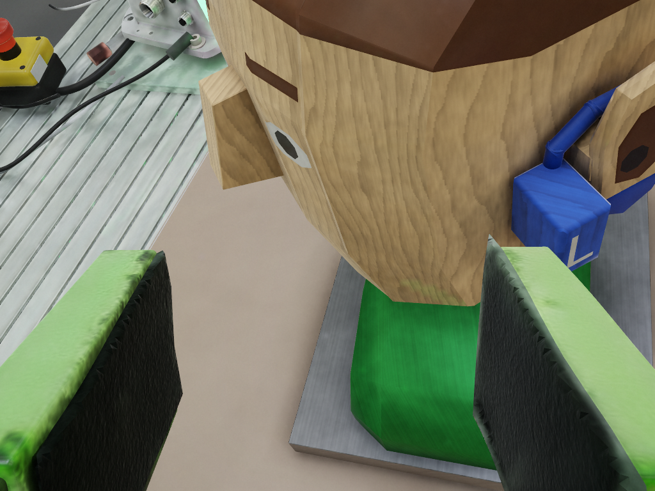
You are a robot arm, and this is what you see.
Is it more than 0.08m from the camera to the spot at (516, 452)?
no
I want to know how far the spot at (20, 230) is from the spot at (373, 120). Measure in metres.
0.641m
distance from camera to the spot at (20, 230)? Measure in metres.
0.684m
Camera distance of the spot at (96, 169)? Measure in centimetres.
71.6cm
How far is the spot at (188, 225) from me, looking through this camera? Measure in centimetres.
42.5cm
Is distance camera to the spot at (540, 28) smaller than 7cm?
no
